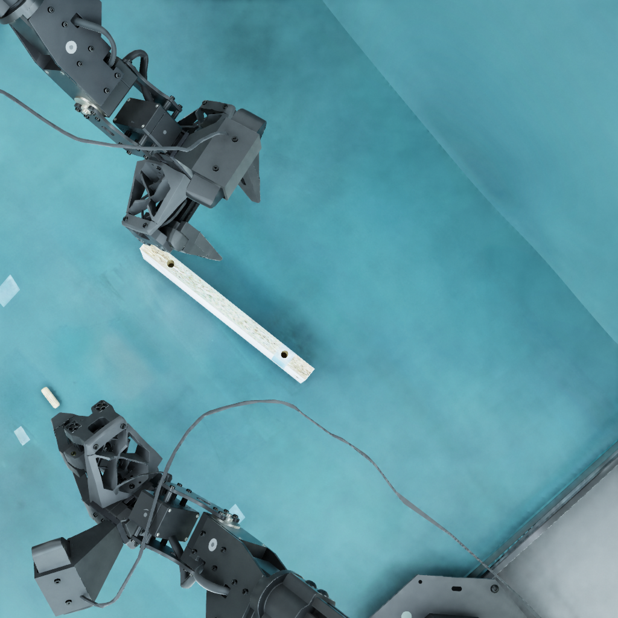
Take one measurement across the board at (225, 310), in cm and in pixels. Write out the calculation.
Physical size ≈ 22.0 cm
Edge pixels: (142, 245), (308, 376)
Apparent size = √((308 − 142)² + (376 − 245)²) = 211 px
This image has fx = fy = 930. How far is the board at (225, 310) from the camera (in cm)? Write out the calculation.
Distance = focal length × physical size / apparent size = 930 × 22.0 / 211 = 97.0 cm
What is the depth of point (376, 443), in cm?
101.6
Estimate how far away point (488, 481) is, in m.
1.022
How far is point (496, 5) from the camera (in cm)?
83.8
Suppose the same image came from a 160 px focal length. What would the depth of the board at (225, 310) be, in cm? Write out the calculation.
Distance = focal length × physical size / apparent size = 160 × 22.0 / 211 = 16.7 cm
